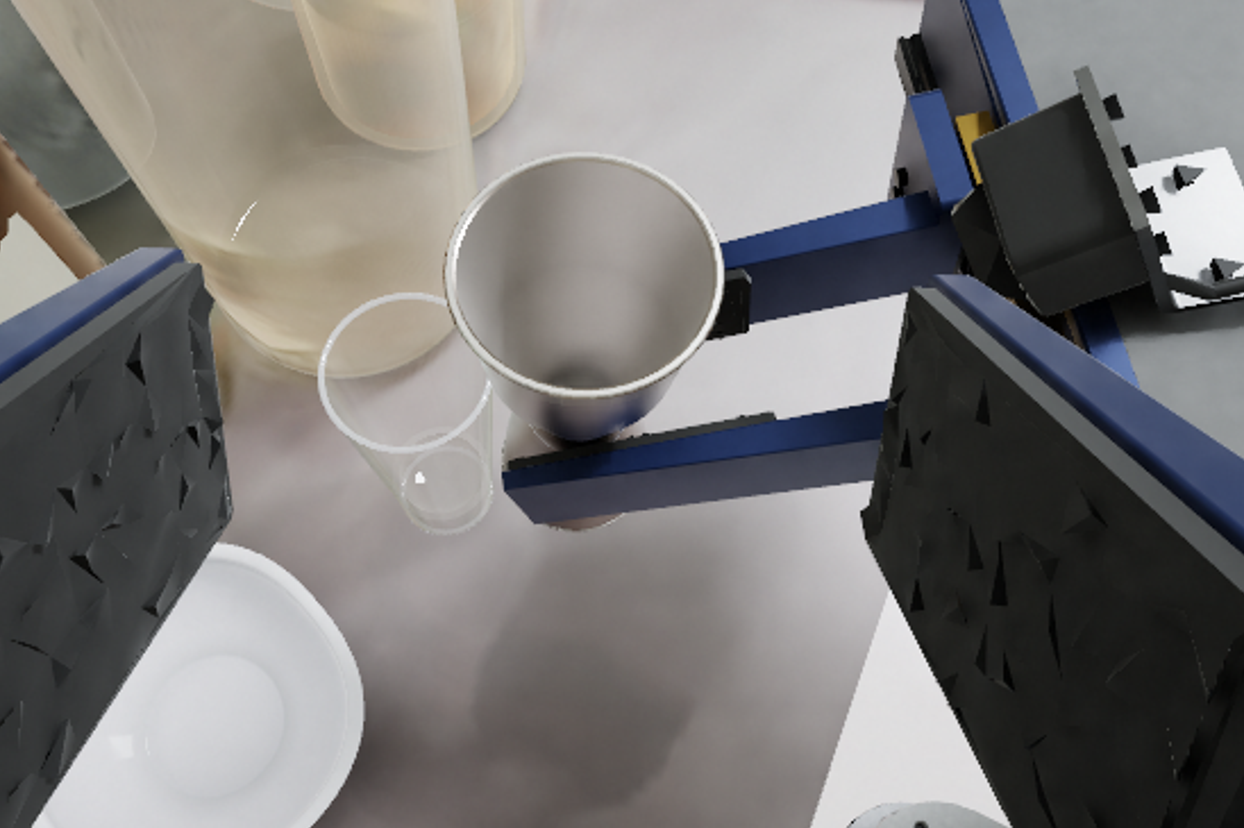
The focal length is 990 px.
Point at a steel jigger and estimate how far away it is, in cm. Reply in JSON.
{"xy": [545, 286], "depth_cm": 18.3}
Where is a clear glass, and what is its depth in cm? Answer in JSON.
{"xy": [407, 436], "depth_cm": 34.3}
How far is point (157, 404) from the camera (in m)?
0.08
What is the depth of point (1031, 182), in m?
0.14
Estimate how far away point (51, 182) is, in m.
0.38
